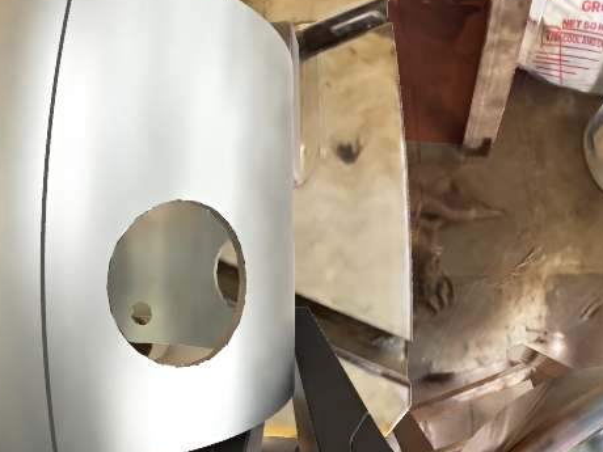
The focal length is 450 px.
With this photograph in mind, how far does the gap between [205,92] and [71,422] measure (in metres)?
0.050

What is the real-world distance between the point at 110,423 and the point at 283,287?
0.131ft

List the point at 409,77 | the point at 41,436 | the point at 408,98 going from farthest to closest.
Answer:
the point at 408,98 > the point at 409,77 > the point at 41,436

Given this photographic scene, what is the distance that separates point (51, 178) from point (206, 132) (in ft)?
0.076

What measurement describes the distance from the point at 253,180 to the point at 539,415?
1.312 ft

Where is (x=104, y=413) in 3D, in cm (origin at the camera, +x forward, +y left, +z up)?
(4.9, 2.5, -2.4)

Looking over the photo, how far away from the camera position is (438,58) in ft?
2.529

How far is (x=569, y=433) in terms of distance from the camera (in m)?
0.244

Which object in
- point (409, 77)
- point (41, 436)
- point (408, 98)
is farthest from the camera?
point (408, 98)

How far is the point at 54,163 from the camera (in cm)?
4.9

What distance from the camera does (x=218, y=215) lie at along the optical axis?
6.4 cm

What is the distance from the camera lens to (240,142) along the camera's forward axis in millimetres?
69

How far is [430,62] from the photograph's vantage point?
0.783m

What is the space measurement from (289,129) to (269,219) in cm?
2.2

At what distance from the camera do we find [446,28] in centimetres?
70.4

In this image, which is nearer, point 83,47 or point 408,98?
point 83,47

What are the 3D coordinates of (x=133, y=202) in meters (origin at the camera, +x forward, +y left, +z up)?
(0.054, 0.022, 0.003)

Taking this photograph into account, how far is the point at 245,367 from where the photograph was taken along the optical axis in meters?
0.067

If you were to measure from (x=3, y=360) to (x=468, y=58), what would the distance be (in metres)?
0.859

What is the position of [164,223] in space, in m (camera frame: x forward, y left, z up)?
(0.145, 0.046, 0.001)

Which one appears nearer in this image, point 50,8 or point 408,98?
point 50,8

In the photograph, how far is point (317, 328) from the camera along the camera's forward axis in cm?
9.6
